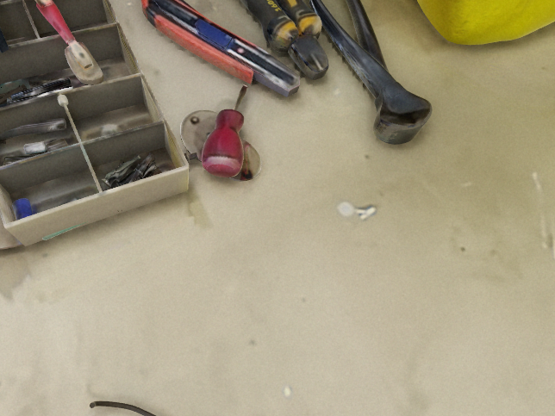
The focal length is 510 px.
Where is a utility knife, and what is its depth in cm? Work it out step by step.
Position in the image: (256, 62)
Opposite edges: (204, 60), (225, 29)
Span in the image = √((225 − 204)² + (60 − 29)²) = 37 px
True span ≈ 3.0 cm
Depth = focal length × true span ÷ span in the image = 510 × 3.0 ÷ 37 = 41.4 cm
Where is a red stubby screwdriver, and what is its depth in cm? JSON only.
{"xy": [221, 155], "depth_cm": 36.5}
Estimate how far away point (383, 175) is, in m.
0.404
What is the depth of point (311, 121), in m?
0.416
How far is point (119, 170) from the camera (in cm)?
36.9
